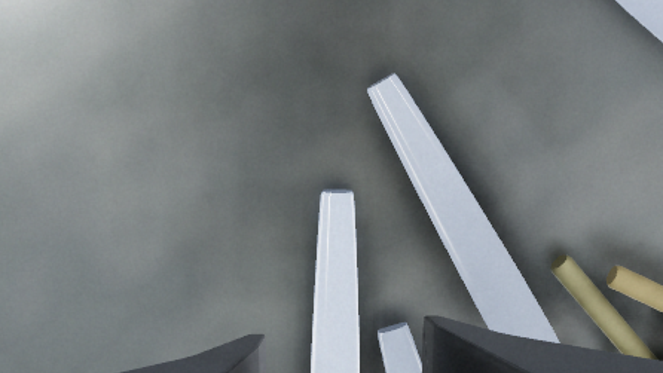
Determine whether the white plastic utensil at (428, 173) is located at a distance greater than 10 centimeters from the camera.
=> yep
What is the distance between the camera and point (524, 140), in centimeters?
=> approx. 21.7 centimeters
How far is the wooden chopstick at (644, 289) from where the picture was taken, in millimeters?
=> approx. 216 millimeters
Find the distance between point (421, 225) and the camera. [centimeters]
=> approx. 22.2 centimeters
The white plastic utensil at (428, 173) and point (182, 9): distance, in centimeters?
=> approx. 5.5 centimeters
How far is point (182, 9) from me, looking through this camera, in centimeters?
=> approx. 20.8 centimeters
